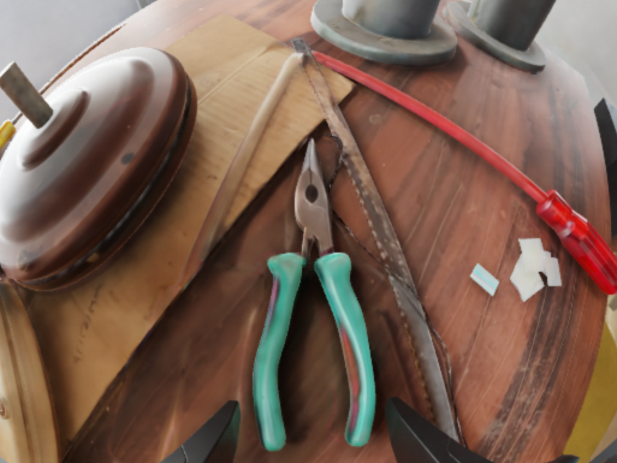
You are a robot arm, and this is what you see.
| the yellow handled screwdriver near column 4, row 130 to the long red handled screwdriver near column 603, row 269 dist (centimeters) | 54.4 |
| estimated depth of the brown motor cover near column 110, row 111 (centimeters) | 10.7 |
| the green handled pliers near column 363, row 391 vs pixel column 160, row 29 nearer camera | green handled pliers near column 363, row 391 |
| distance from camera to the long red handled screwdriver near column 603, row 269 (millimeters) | 119 |
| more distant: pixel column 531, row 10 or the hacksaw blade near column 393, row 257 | pixel column 531, row 10 |
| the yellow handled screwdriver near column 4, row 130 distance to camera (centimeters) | 15.9 |
